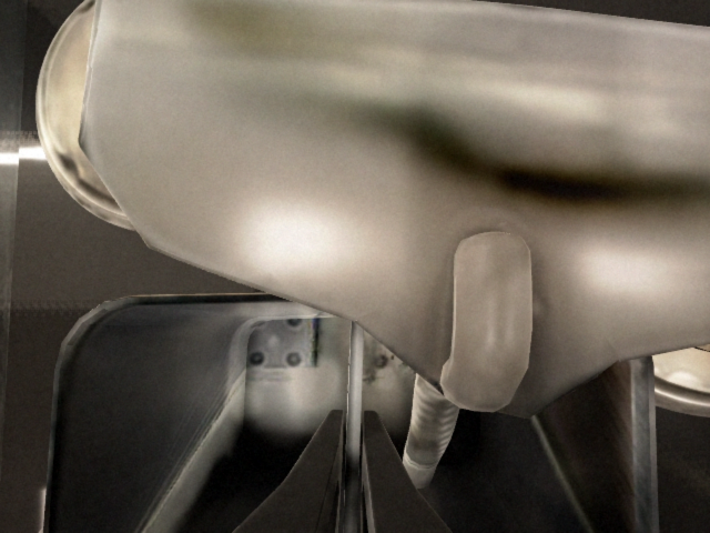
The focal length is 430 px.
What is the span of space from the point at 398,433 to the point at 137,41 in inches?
6.66

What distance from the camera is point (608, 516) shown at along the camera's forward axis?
0.311 ft

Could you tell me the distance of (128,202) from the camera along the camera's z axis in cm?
7.8

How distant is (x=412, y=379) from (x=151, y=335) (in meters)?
0.112

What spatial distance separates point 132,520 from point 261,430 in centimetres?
7.9

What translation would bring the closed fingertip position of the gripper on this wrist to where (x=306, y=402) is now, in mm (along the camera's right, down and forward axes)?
(-21, 19, 82)

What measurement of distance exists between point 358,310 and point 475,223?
2.6 centimetres

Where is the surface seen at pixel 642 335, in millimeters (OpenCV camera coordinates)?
(51, 12, 76)

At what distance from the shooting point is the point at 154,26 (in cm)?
7.5

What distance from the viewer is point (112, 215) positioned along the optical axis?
0.205 m

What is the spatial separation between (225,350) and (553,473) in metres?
0.122

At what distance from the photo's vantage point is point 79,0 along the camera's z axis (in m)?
0.220

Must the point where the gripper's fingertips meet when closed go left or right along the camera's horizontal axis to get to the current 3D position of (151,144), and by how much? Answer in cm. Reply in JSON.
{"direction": "left", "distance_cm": 3.6}

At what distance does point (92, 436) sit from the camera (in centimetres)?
9.9

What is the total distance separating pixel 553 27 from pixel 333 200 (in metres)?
0.050

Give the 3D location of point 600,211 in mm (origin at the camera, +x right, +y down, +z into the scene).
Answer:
(42, -9, 73)

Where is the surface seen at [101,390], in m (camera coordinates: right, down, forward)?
(-0.060, 0.029, 0.101)

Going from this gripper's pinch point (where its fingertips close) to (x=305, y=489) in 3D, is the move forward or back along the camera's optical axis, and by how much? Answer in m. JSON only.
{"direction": "back", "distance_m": 0.039}

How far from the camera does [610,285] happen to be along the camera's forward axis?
0.244ft

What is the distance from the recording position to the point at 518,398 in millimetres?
79

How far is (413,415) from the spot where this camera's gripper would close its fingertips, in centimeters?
1.9

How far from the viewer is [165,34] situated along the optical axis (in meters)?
0.075
